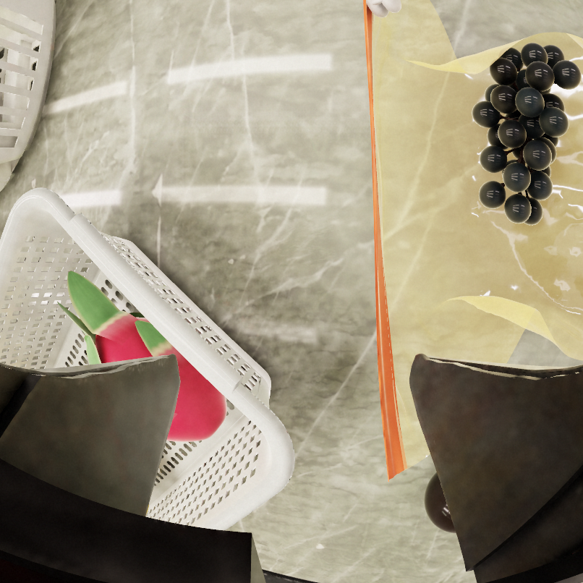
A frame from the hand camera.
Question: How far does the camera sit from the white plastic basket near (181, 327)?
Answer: 19.4 centimetres from the camera.

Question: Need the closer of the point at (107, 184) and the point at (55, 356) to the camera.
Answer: The point at (107, 184).

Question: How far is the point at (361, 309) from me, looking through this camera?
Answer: Roughly 27.7 centimetres.

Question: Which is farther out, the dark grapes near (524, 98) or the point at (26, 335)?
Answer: It's the point at (26, 335).

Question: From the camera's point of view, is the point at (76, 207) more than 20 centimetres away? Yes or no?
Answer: yes

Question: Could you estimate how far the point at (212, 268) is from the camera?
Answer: It's about 30.1 centimetres away.

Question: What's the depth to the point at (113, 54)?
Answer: The point at (113, 54) sits about 28.5 centimetres away.

